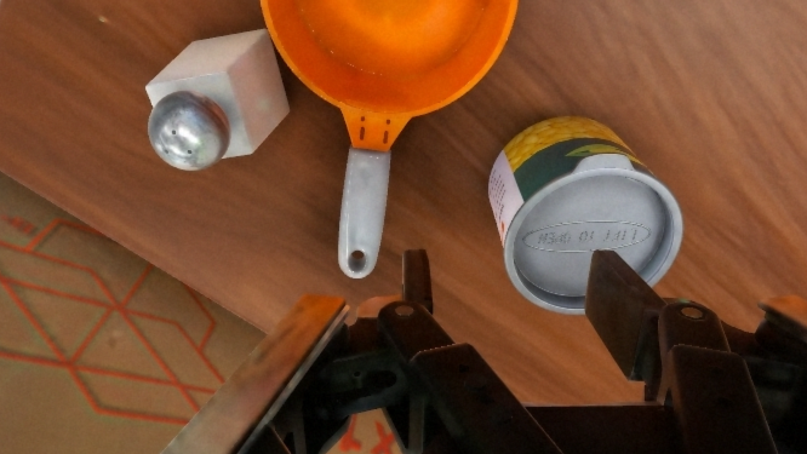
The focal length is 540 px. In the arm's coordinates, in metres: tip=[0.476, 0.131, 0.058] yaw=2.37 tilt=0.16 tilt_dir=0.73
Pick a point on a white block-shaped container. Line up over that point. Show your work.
White block-shaped container: pixel (193, 109)
Where the gripper would land: (473, 157)
Gap right in the picture ≈ -0.096 m
Gap up in the picture ≈ 0.044 m
Picture right, in the arm's axes = (cos(yaw), sin(yaw)) = (cos(2.37), sin(2.37)) = (-0.717, 0.697)
Picture up, in the arm's axes = (-sin(yaw), cos(yaw)) = (-0.697, -0.717)
Move = gap right * picture right + gap up * picture up = -0.096 * (-0.717, 0.697) + 0.044 * (-0.697, -0.717) = (0.038, -0.098) m
Goal = tip + move = (0.476, 0.131) + (0.038, -0.098) = (0.514, 0.033) m
Length of the move = sqrt(0.038^2 + (-0.098)^2) = 0.105 m
Lined up already (within 0.02 m)? 0.105 >= 0.02, so no
